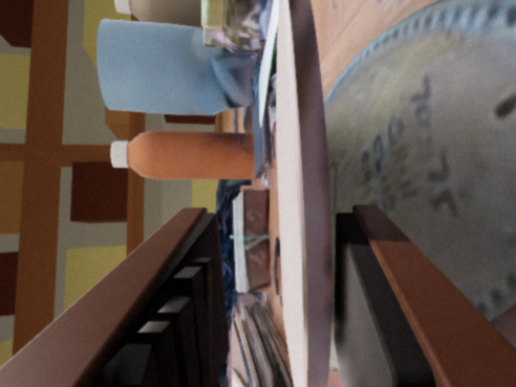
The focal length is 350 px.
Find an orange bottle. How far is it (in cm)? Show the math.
Position in the image: (169, 148)
Opposite edges: (190, 131), (190, 179)
Size in pixels = 179 - 131 = 48 px
True size ≈ 7.4 cm
Distance = focal length × true size / size in pixels = 350 × 7.4 / 48 = 54.0 cm
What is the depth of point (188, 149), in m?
0.525
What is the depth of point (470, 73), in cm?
10.8
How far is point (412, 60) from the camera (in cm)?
13.6
